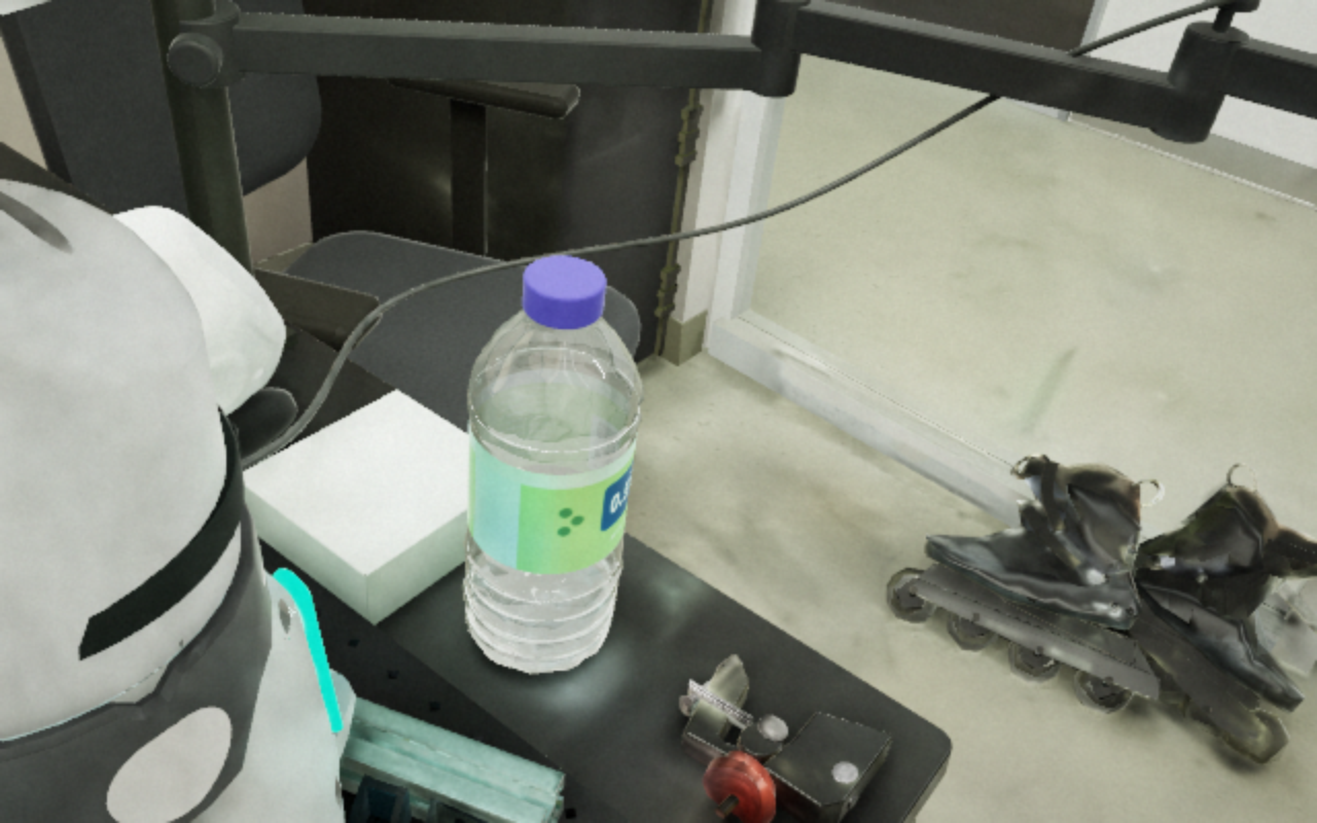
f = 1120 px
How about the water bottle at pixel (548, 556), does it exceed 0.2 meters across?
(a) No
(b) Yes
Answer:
a
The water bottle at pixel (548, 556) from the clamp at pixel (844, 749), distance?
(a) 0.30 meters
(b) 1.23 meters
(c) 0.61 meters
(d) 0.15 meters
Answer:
d
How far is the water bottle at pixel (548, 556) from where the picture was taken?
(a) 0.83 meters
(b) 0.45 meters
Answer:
b
